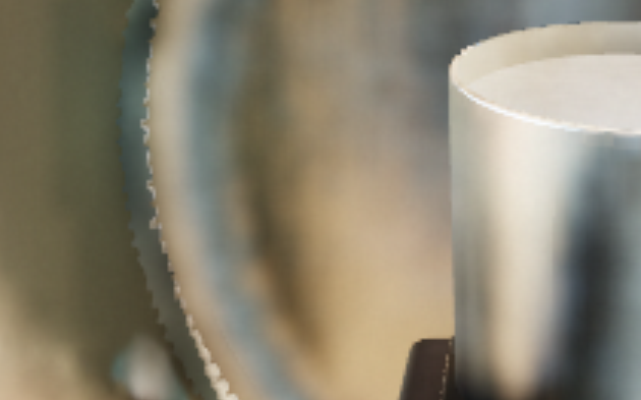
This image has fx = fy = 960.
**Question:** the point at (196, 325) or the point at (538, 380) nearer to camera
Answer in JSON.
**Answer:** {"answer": "point at (538, 380)"}

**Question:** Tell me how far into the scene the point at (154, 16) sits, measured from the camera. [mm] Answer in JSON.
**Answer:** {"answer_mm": 142}

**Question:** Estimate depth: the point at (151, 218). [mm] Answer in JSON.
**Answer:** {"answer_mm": 152}

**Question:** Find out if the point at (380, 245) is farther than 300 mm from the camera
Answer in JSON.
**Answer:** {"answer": false}

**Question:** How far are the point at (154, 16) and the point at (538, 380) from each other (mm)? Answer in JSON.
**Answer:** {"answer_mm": 90}

